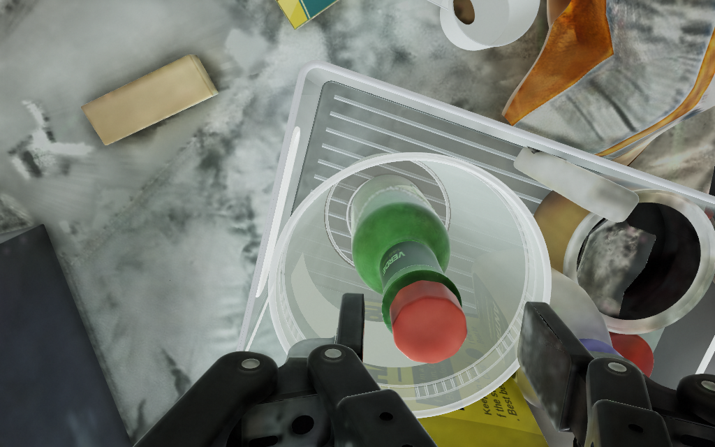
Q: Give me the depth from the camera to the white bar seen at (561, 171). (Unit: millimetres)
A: approx. 269 mm
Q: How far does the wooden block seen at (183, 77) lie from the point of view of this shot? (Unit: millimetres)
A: approx. 300 mm
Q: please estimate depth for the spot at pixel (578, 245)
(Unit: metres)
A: approx. 0.279 m
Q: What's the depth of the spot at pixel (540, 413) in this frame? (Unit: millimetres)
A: approx. 253 mm
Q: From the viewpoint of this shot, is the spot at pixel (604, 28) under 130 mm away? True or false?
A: false
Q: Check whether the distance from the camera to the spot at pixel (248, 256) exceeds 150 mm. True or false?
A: true
